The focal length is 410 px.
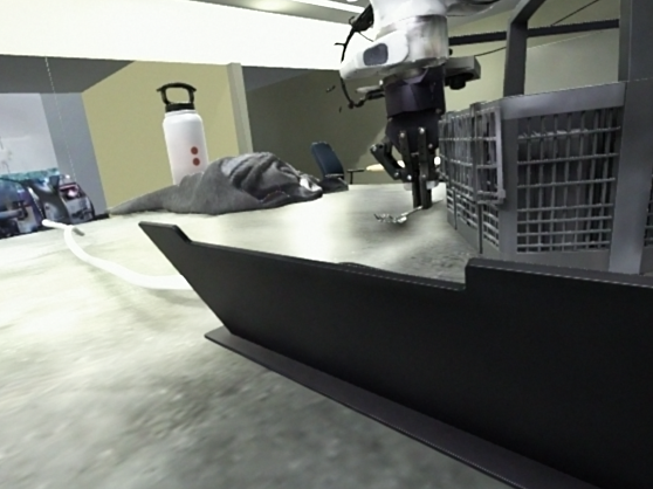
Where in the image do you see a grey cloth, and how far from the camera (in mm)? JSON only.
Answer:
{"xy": [252, 188], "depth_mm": 799}

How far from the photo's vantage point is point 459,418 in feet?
0.48

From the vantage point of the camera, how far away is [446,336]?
11.2cm

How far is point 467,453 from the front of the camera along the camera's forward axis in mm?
141

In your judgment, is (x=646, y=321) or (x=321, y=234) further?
(x=321, y=234)

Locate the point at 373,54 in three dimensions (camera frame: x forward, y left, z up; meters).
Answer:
(0.501, -0.049, 0.222)

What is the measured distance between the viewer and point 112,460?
14.6 cm

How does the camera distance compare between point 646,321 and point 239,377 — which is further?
point 239,377

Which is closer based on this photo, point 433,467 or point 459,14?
point 433,467

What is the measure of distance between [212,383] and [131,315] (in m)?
0.13

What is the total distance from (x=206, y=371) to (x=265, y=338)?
3.5cm

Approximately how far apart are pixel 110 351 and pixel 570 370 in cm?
23.6

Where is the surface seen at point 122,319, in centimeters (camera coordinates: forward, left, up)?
(28.3, 15.2, -5.6)

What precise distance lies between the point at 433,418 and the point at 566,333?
3.39 inches

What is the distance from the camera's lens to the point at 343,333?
0.15 m

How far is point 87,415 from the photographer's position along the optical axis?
17.3cm

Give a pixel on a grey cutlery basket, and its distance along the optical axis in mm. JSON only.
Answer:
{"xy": [575, 142], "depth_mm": 325}

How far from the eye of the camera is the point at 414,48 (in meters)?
0.50

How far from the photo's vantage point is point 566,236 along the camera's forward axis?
34.1cm
